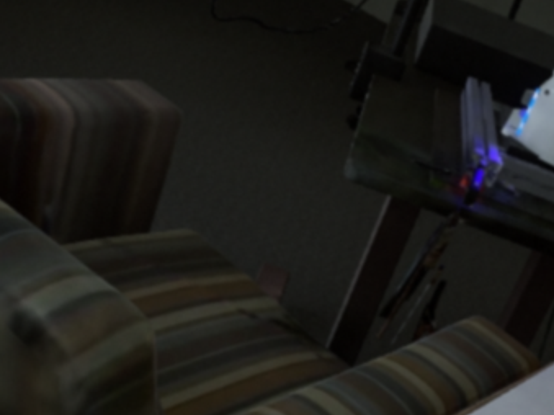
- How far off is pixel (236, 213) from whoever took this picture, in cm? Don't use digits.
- Two hundred seventy-six centimetres
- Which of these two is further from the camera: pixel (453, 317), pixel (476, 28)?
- Pixel (453, 317)
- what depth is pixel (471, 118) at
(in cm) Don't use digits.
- One hundred fifty-one centimetres
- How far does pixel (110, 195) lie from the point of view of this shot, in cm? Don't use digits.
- One hundred fifty-eight centimetres
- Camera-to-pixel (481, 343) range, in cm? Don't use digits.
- One hundred twenty centimetres
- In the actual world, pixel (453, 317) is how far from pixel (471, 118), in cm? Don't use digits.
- One hundred twenty-one centimetres
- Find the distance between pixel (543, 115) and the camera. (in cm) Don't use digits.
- One hundred thirty-nine centimetres
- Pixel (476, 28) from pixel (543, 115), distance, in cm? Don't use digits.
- Fifty-seven centimetres
